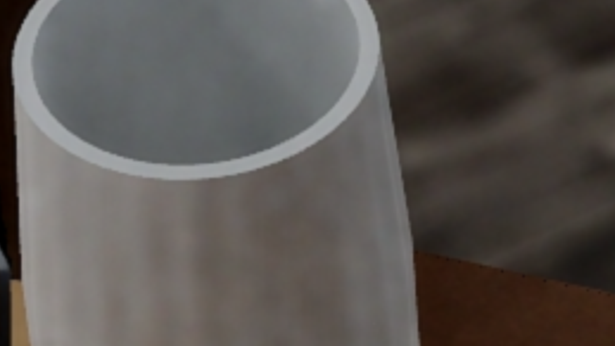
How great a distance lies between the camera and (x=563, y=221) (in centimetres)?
174.6

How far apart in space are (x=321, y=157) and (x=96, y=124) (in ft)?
0.250

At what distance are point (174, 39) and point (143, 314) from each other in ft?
0.221

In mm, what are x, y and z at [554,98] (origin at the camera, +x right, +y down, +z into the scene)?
(167, -51, 1828)

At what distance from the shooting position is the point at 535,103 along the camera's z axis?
5.989 feet

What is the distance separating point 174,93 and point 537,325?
738 mm

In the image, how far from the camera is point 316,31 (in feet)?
1.727

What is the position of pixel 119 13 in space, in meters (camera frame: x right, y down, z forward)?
(-0.037, -0.032, 0.528)

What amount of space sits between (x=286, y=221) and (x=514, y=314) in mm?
799

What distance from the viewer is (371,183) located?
0.501 m

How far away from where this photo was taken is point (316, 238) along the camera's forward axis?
19.44 inches

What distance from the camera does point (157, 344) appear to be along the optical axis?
19.78 inches

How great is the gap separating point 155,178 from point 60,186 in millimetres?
23

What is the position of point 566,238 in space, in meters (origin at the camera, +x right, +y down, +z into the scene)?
(0.166, 0.042, 1.736)

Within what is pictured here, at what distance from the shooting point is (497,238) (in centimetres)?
173.9

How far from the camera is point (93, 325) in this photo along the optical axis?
1.664 feet

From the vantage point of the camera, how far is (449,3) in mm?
1901
